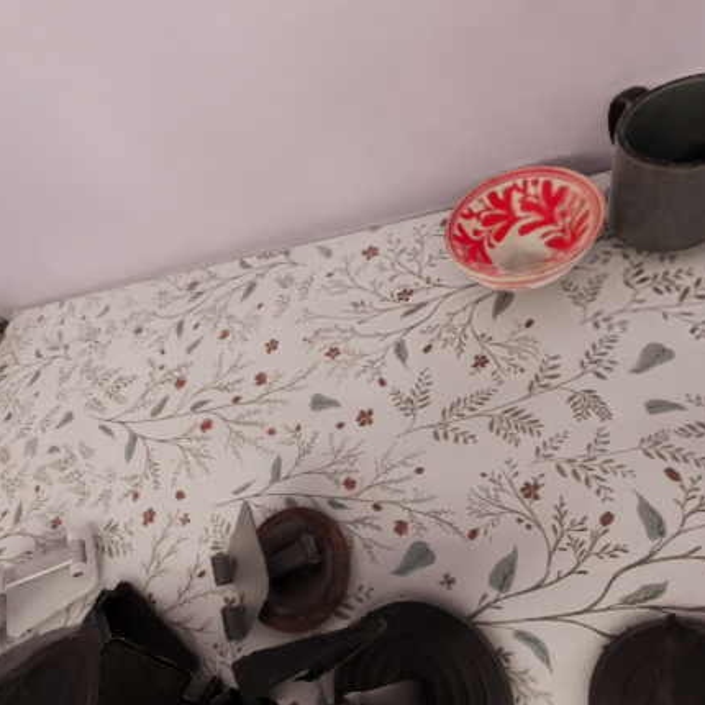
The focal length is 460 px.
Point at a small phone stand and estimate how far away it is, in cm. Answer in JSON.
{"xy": [294, 594], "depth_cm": 35.6}
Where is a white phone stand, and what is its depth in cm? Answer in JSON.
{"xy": [48, 587], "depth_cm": 45.8}
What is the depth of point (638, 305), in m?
0.358
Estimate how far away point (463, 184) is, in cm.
48.4
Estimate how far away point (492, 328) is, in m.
0.399
